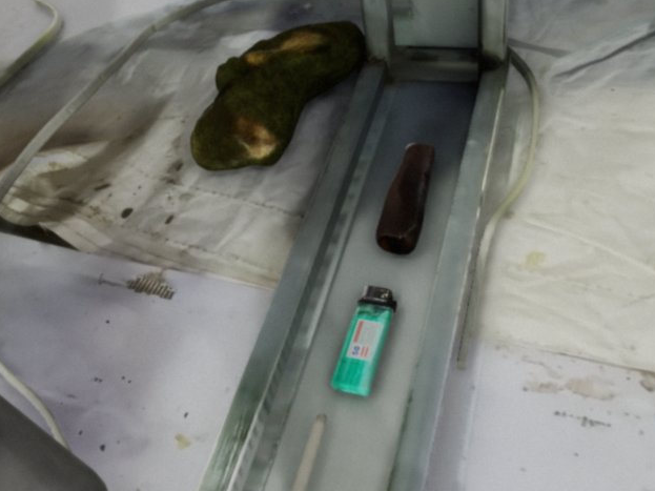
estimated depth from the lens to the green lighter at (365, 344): 45.0 centimetres
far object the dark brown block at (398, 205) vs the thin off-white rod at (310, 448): the dark brown block
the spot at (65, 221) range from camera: 57.9 centimetres
